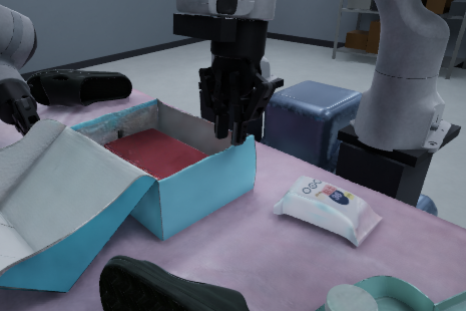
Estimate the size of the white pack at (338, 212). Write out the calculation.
Physical size ~ 13.6 cm
Opposite edges: (286, 192), (374, 227)
Size in pixels = sqrt((374 - 286)**2 + (227 - 192)**2) = 95 px
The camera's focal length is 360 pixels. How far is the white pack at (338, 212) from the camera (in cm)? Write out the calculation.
Depth = focal length * physical size / size in pixels = 360 * 13.6 / 95 = 51.5 cm
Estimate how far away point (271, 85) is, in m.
0.473
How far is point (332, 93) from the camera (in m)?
0.956
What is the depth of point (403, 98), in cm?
66.7
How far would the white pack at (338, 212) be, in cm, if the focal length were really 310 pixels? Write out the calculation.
Depth = focal length * physical size / size in pixels = 310 * 13.6 / 95 = 44.4 cm
